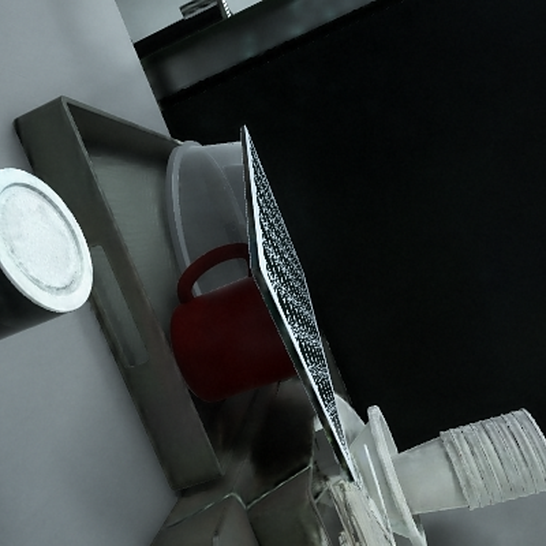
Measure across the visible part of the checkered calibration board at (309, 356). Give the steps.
Physical span ≈ 22.7 cm
Endpoints: (244, 187), (353, 467)
Apparent span = √((353 - 244)² + (467 - 187)²) = 300 px
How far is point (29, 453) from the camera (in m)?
0.221
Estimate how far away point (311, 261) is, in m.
0.695
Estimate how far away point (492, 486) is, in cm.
50.4
